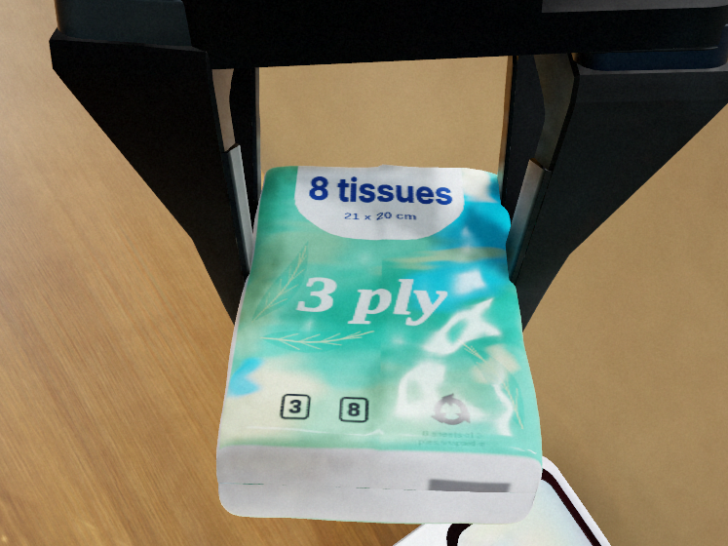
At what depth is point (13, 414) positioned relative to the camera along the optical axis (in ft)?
1.230

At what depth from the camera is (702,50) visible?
0.345 ft

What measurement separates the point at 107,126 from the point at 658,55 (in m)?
0.074

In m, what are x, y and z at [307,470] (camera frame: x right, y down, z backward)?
(-0.009, 0.031, -0.132)

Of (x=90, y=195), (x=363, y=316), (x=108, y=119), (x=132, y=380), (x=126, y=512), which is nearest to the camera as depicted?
(x=108, y=119)

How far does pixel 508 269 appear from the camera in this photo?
15.6 centimetres

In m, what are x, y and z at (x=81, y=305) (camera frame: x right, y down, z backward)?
(-0.145, 0.017, -0.435)

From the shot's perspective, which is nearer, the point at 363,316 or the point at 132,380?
the point at 363,316

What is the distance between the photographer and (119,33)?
10.8 cm

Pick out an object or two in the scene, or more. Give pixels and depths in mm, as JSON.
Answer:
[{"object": "teal tissue pack", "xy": [413, 411], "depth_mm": 131}]

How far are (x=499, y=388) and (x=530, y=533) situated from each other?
0.350 meters

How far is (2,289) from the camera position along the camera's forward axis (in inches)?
16.13

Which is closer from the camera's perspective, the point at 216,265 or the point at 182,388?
the point at 216,265

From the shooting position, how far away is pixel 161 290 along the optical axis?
478 millimetres

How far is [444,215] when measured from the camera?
165 mm

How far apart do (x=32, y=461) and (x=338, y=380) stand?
0.916ft

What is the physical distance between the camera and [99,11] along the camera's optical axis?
0.106 metres

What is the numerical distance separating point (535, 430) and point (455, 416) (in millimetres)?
13
